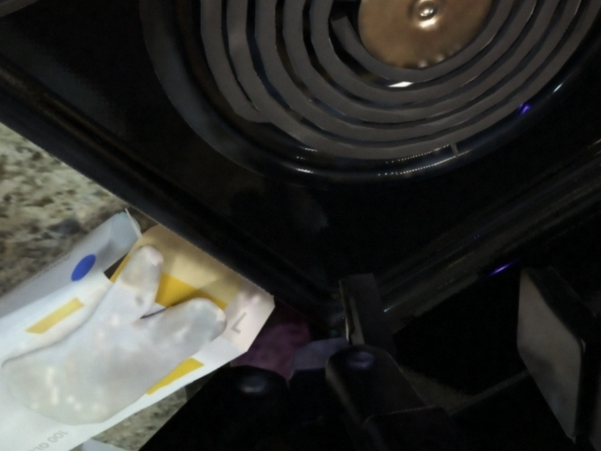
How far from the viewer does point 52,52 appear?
11.57 inches

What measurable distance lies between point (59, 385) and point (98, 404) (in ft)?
0.092

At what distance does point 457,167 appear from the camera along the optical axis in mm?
400

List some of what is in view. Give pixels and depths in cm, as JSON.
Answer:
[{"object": "disposable glove", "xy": [132, 361], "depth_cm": 44.4}]

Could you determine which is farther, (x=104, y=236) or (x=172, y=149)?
(x=104, y=236)

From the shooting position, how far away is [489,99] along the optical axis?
13.94 inches

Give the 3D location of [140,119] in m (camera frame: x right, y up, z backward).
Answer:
(-0.074, 0.049, -0.329)

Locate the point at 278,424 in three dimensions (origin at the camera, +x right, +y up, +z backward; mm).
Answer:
(-3, -32, -113)

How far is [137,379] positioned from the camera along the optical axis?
1.485 feet

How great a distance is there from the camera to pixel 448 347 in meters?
0.442

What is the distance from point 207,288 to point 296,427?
1.103ft

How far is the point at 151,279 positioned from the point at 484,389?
0.204 m

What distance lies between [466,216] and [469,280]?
0.142ft

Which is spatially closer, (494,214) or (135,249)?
(135,249)

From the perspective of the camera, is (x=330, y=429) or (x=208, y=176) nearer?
(x=330, y=429)

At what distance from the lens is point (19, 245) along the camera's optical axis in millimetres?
446

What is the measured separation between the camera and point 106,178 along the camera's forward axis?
0.343 metres

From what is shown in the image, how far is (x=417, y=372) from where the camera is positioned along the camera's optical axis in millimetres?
447
